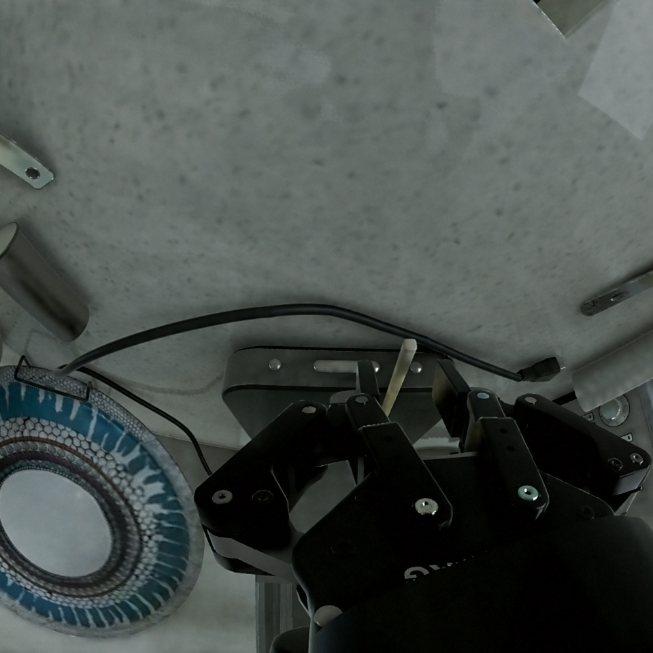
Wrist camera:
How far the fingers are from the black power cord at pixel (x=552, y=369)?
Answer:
18.0 centimetres
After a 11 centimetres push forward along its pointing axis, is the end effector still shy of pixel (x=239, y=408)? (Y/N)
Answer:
N
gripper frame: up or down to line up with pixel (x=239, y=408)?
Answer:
down
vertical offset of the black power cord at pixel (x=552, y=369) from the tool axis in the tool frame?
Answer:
4.0 centimetres down
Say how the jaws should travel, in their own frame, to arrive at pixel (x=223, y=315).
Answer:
9.1 centimetres left, 2.8 centimetres up, 1.8 centimetres forward
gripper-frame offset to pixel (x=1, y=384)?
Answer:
43.2 centimetres left, 6.9 centimetres down, 8.8 centimetres forward
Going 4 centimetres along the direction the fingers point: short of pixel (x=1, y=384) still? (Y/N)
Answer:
Y
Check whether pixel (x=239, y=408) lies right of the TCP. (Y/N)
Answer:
N
